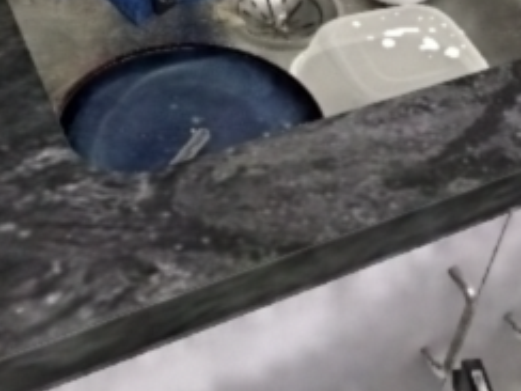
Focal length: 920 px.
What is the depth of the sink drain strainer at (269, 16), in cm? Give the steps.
Actual size: about 10.0 cm
Endpoints: (219, 16), (320, 16)
Apparent size = 320 - 219 = 101 px
Distance = focal length * actual size / apparent size = 920 * 10.0 / 101 = 91.1 cm
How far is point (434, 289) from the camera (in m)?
0.629
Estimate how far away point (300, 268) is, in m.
0.514
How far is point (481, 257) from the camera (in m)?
0.630
